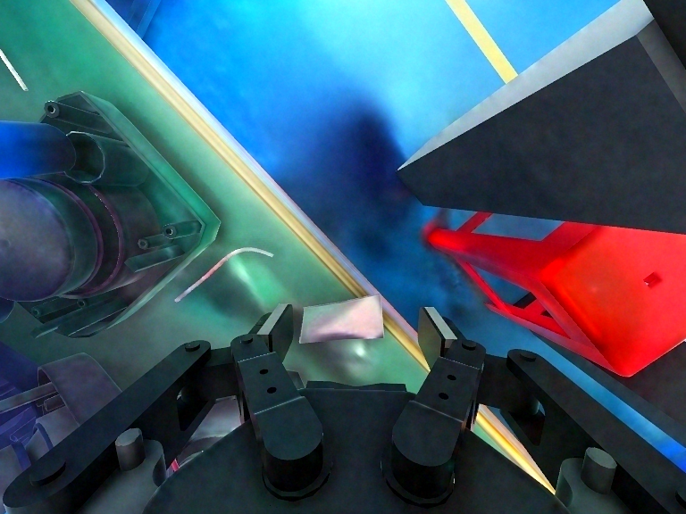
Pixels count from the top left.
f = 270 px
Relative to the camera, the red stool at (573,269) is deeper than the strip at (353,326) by 29.3 centimeters.
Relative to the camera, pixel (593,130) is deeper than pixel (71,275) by 7.2 centimeters.
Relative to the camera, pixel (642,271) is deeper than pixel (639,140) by 27.9 centimeters.
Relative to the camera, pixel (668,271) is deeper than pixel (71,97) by 32.0 centimeters.
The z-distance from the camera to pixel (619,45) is 14.0 centimeters.
